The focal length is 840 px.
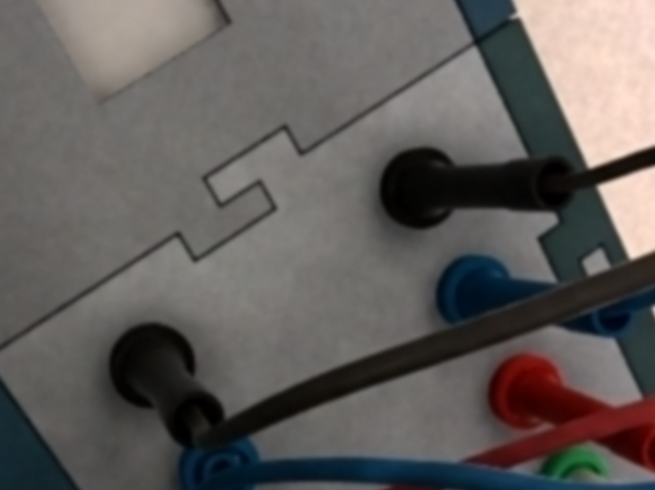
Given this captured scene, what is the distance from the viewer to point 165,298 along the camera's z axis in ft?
0.450

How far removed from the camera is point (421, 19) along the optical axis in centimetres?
14.9

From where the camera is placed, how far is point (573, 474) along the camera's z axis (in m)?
0.167

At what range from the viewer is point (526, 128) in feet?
0.522

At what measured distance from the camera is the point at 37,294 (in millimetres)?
129

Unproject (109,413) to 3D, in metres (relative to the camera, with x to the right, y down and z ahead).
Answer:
(-0.037, 0.028, 0.136)

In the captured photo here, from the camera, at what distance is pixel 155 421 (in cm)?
13.9

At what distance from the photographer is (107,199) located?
0.132 metres

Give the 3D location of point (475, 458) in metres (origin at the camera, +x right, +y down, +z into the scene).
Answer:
(0.013, 0.020, 0.080)

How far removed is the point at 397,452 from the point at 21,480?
2.68 inches

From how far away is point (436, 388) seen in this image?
15.8 centimetres

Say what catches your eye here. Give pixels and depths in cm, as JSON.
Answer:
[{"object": "black plug", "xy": [163, 374], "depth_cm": 11.8}]
